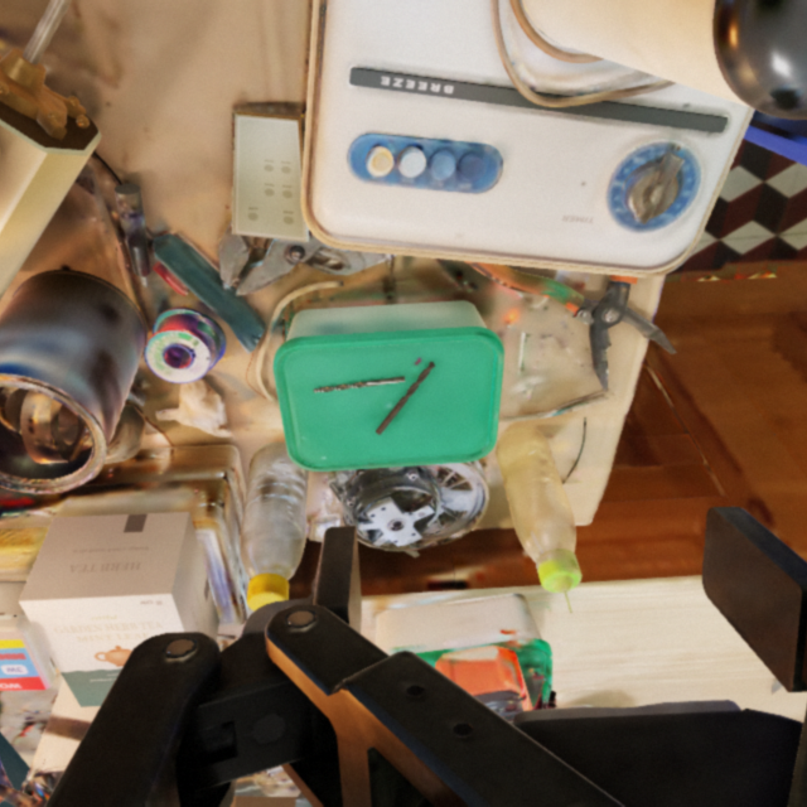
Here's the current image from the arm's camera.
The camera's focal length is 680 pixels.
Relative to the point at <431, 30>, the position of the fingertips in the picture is lower.
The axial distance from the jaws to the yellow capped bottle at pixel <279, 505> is 15 inches.
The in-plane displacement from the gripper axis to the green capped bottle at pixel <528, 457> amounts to 4 inches right and 5 inches down.
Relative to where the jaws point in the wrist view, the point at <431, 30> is 7 inches up.
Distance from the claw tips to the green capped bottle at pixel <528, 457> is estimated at 17 inches.
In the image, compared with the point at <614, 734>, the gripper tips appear higher.
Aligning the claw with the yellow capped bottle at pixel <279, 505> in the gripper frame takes 5 inches left and 6 inches down.
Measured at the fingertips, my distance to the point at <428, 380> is 14 inches.
